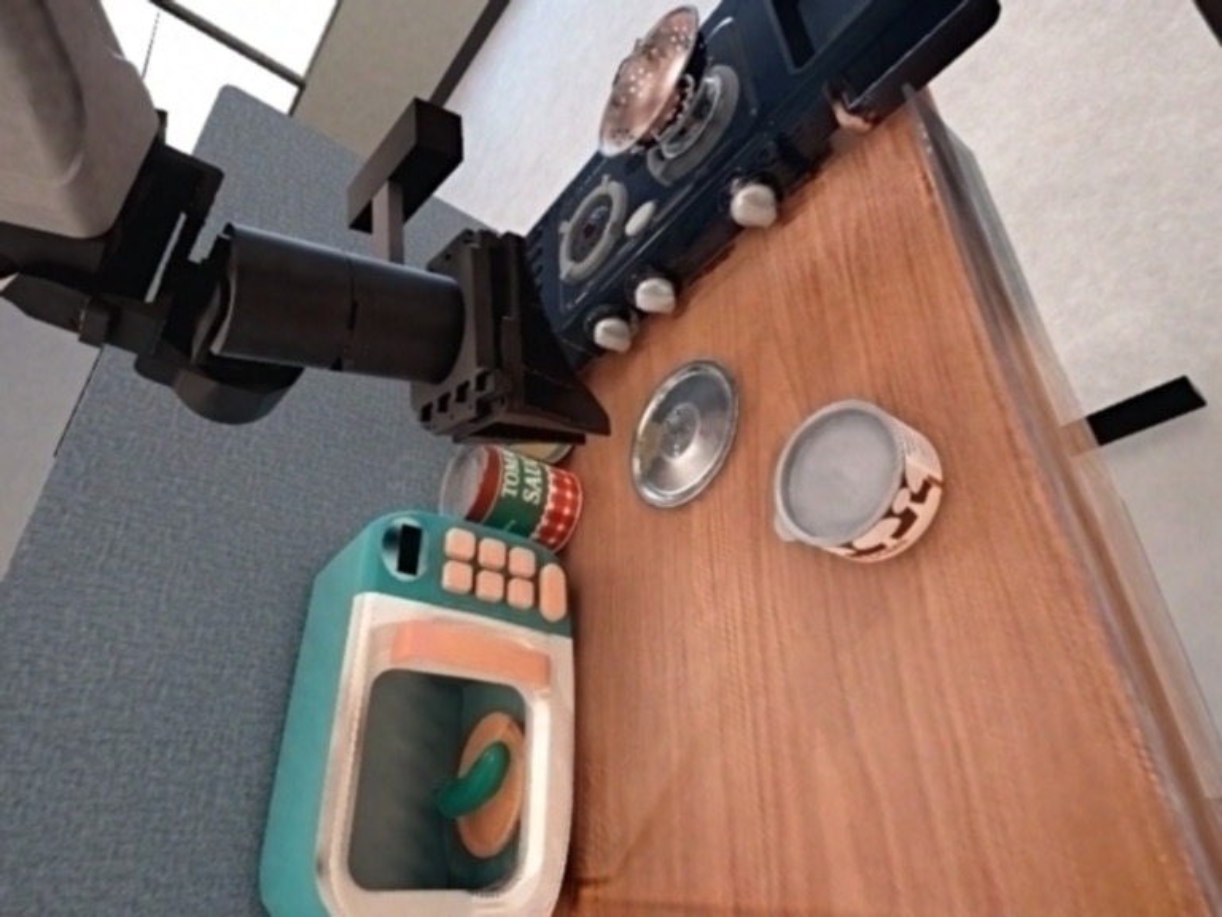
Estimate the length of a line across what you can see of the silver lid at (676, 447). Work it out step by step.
Physical size ≈ 9.9 cm
Opposite edges: (649, 504), (719, 363)
Apparent size = sqrt((719 - 649)^2 + (504 - 363)^2) = 157 px
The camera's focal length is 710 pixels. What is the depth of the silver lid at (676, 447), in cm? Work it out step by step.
Distance from the camera = focal length * physical size / apparent size = 710 * 9.9 / 157 = 44.8 cm
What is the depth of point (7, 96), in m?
0.203
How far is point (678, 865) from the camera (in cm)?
35.2
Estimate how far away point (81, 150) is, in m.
0.224
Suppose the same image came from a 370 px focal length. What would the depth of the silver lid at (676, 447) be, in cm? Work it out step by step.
Distance from the camera = focal length * physical size / apparent size = 370 * 9.9 / 157 = 23.3 cm
